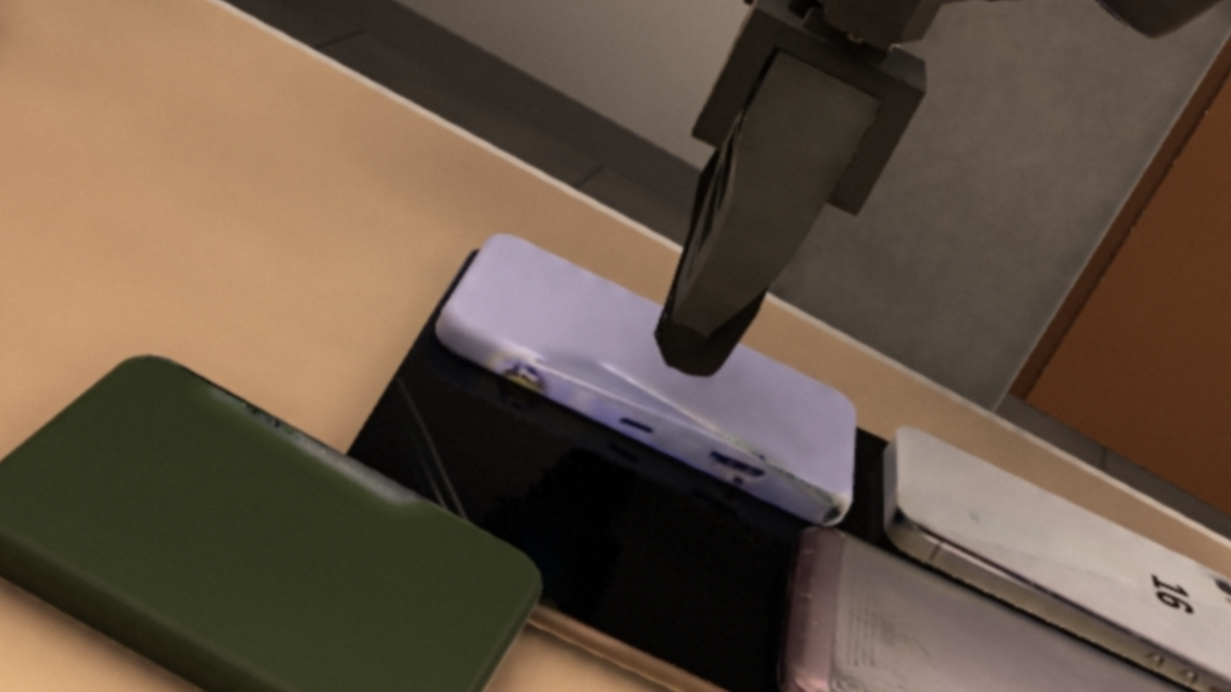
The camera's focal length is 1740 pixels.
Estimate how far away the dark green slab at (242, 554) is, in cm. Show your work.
Real size ≈ 9.6 cm
Edges: (29, 436), (485, 689)
Apparent size = sqrt((485 - 29)^2 + (689 - 436)^2) = 521 px
Depth = focal length * real size / apparent size = 1740 * 9.6 / 521 = 32.1 cm
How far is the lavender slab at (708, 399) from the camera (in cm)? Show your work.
Real size ≈ 11.3 cm
Edges: (459, 282), (854, 469)
Apparent size = sqrt((854 - 459)^2 + (469 - 282)^2) = 437 px
Depth = focal length * real size / apparent size = 1740 * 11.3 / 437 = 45.0 cm
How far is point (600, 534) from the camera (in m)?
0.39
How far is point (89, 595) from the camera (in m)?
0.30
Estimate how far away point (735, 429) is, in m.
0.44
